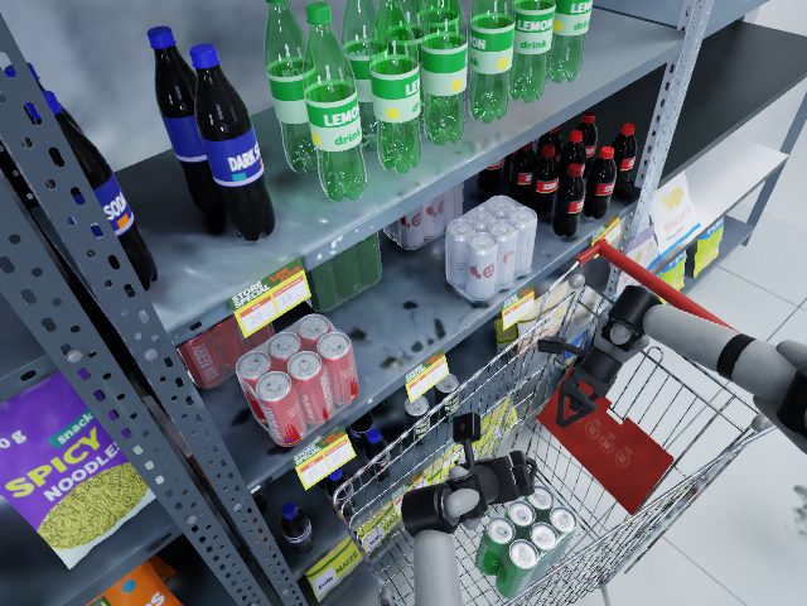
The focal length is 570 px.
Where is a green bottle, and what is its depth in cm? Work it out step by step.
Location: (445, 30)
Edges: (422, 73), (466, 73)
Size in the image = 466 - 422 = 44 px
True size ≈ 6.2 cm
Distance = focal length * true size / size in the image = 570 * 6.2 / 44 = 80.3 cm
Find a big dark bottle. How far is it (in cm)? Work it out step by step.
Location: (249, 210)
Edges: (205, 68), (260, 234)
Size in the image = sqrt((260 - 205)^2 + (234 - 68)^2) = 175 px
True size ≈ 20.6 cm
Distance = focal length * true size / size in the image = 570 * 20.6 / 175 = 67.1 cm
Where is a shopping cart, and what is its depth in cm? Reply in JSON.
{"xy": [608, 457], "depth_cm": 114.3}
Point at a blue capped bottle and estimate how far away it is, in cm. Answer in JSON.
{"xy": [298, 529], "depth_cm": 111.8}
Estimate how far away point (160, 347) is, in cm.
64.1
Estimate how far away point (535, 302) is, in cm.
147.1
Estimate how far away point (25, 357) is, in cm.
56.7
